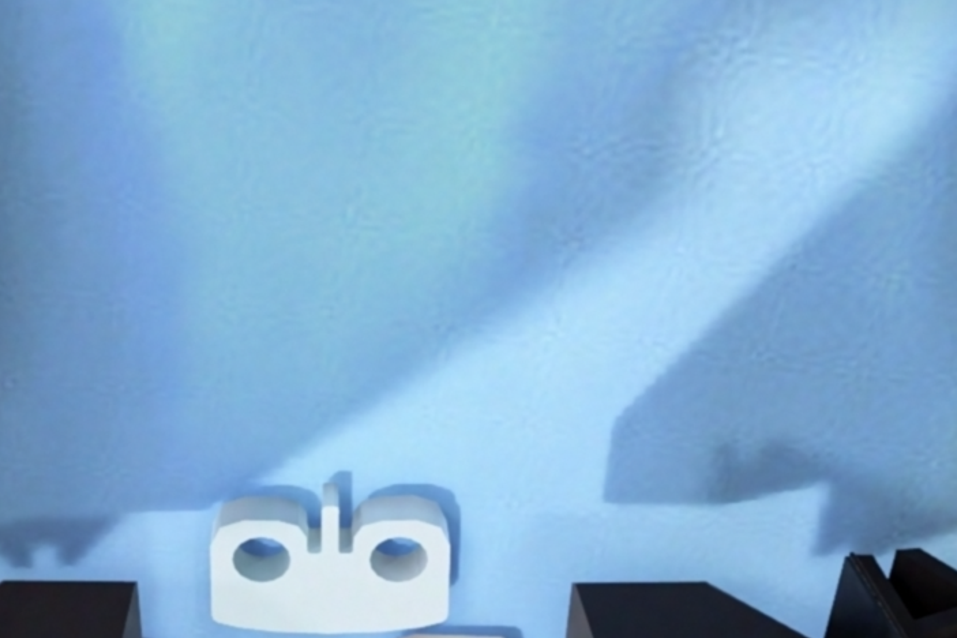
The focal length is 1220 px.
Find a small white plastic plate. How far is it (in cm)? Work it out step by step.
Position in the image: (322, 560)
Opposite edges: (211, 558), (449, 558)
Size in pixels = 449 - 211 = 238 px
True size ≈ 1.8 cm
Distance from the camera = focal length × true size / size in pixels = 1220 × 1.8 / 238 = 9.2 cm
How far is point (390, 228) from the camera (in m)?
0.08
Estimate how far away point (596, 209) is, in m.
0.08
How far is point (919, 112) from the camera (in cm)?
7.9
